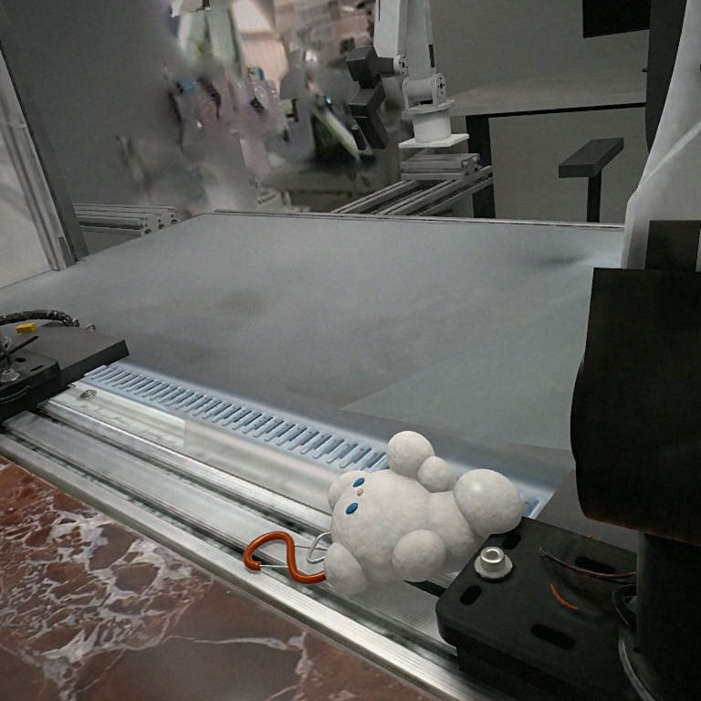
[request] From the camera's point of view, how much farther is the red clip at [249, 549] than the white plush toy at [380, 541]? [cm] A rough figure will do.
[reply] 5 centimeters
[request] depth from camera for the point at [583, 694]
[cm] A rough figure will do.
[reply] 22 centimeters
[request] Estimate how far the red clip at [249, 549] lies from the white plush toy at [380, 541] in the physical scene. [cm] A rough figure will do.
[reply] 8 centimeters
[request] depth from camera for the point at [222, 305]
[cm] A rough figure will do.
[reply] 70 centimeters
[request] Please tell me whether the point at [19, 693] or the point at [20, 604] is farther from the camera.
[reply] the point at [20, 604]
